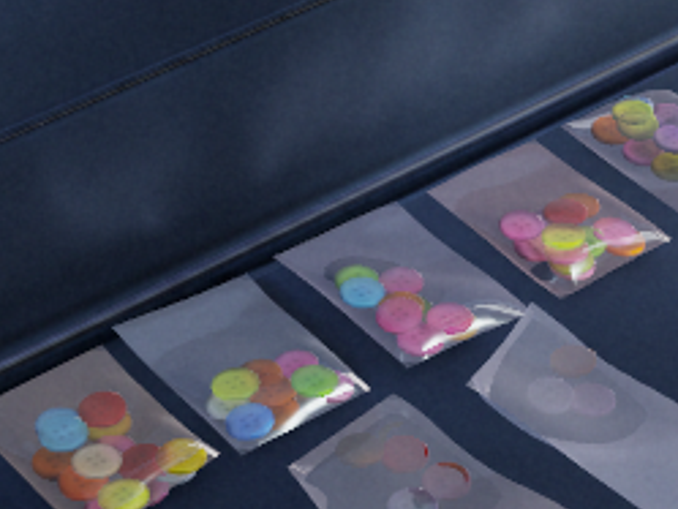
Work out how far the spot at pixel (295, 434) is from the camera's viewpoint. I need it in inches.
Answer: around 24.2 inches
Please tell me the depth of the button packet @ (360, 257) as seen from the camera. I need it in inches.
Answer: around 26.4 inches
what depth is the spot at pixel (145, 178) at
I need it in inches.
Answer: around 25.2 inches
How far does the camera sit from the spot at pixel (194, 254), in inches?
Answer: around 26.5 inches
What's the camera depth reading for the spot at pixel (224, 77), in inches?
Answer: around 25.2 inches
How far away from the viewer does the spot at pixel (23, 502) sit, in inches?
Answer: around 23.4 inches
